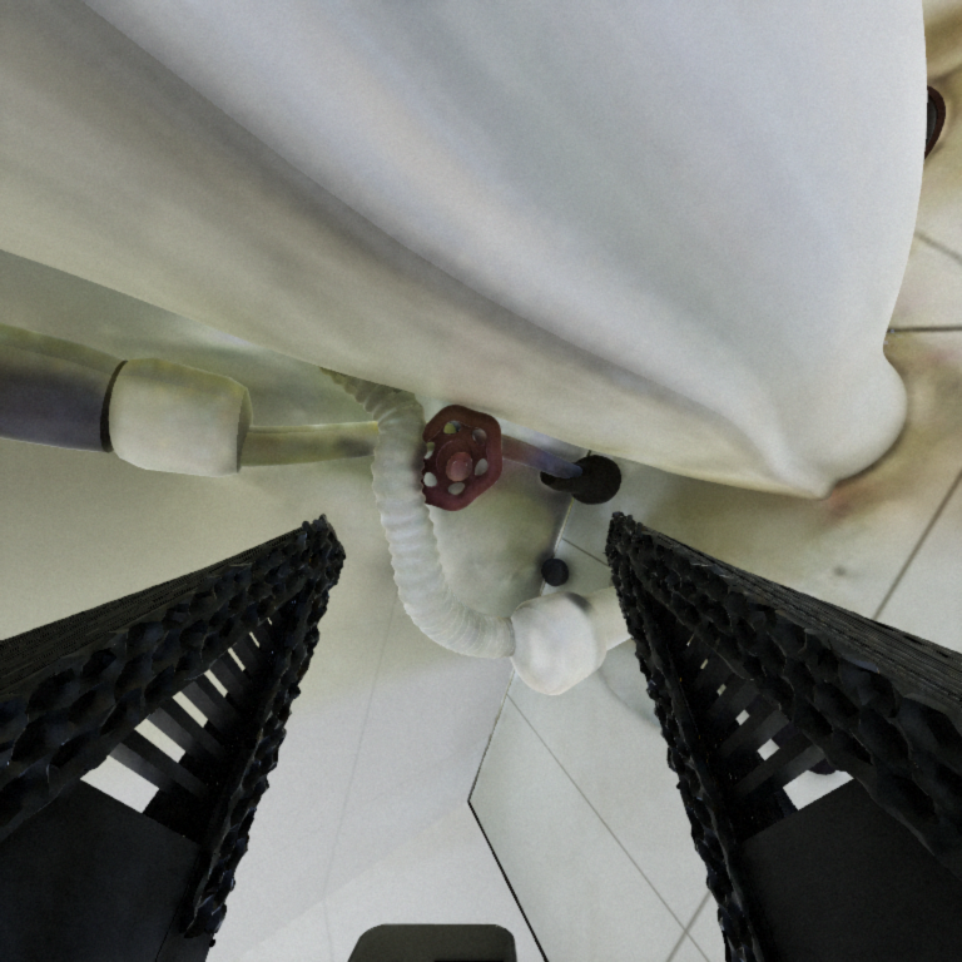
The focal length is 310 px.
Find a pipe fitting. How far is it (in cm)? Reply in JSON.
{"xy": [149, 406], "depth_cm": 12.4}
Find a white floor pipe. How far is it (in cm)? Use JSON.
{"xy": [584, 635], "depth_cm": 22.0}
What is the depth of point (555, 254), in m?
0.05
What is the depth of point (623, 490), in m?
0.41
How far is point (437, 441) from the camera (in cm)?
17.6
